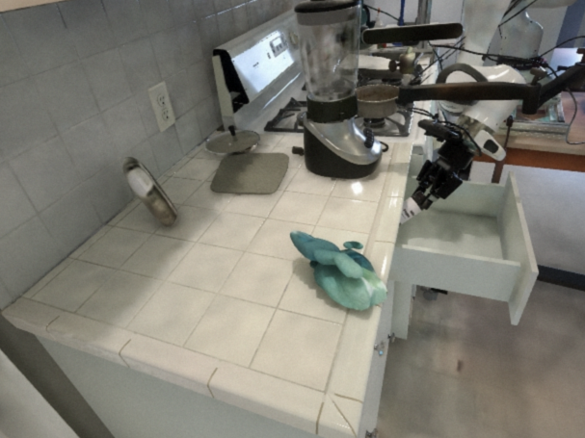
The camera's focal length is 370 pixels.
Camera-to-striped oven mitt @ <146, 185> range? Reply in plain English.
Answer: The depth of the striped oven mitt @ <146, 185> is 0.73 meters.
So how far is the grey pot holder @ <266, 172> from the striped oven mitt @ <146, 185>? Reply in plain English.
Answer: distance from the grey pot holder @ <266, 172> to the striped oven mitt @ <146, 185> is roughly 0.31 meters
What's the length of the vector from pixel <447, 71> to the blender @ <362, 150>? Reply in plain English.
Answer: distance from pixel <447, 71> to the blender @ <362, 150> is roughly 0.26 meters
is the camera less than 3 meters away from pixel <498, 333>
Answer: Yep.
